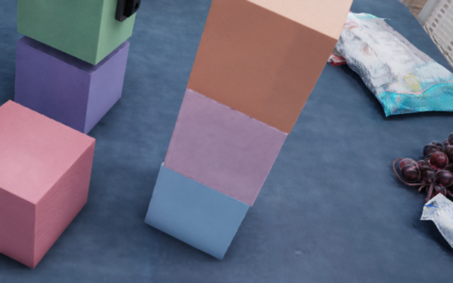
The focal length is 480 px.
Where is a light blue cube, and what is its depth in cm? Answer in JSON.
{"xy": [195, 223], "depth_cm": 36.7}
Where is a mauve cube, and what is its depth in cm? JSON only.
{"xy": [203, 148], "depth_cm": 32.2}
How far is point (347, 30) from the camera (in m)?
0.683
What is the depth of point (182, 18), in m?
0.660
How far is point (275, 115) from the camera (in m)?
0.292
